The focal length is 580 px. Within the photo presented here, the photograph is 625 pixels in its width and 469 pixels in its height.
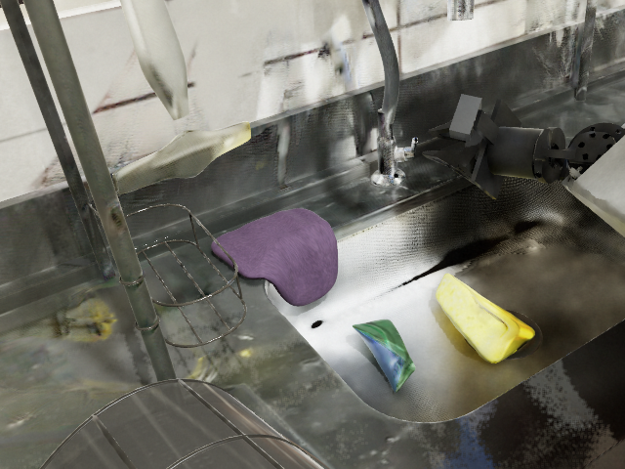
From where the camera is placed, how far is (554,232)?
887 mm

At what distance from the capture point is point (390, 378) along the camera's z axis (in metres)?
0.658

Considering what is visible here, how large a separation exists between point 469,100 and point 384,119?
7.03 inches

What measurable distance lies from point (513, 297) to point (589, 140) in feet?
0.847

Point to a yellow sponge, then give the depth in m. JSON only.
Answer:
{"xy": [500, 328], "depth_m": 0.668}

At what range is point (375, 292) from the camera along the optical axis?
796 millimetres

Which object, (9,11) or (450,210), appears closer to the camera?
(9,11)

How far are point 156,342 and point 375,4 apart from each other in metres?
0.489

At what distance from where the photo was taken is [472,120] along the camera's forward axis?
61.6cm

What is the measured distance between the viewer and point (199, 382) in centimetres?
46.6

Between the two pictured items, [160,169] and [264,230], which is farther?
[264,230]

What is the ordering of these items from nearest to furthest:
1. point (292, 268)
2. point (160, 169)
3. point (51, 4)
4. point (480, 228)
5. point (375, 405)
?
point (51, 4)
point (160, 169)
point (375, 405)
point (292, 268)
point (480, 228)

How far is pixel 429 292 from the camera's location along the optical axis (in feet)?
2.620

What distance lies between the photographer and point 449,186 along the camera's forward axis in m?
0.816

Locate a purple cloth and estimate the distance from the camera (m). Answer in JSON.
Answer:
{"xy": [263, 251], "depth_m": 0.685}

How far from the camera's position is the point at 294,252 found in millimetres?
700

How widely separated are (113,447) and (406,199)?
517 mm

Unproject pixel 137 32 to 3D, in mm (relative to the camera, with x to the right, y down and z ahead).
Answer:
(-103, -118, 336)

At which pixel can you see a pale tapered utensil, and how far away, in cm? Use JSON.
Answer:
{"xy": [162, 62], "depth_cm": 34.6}

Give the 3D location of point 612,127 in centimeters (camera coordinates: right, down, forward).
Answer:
(30.5, -10.9, 59.1)
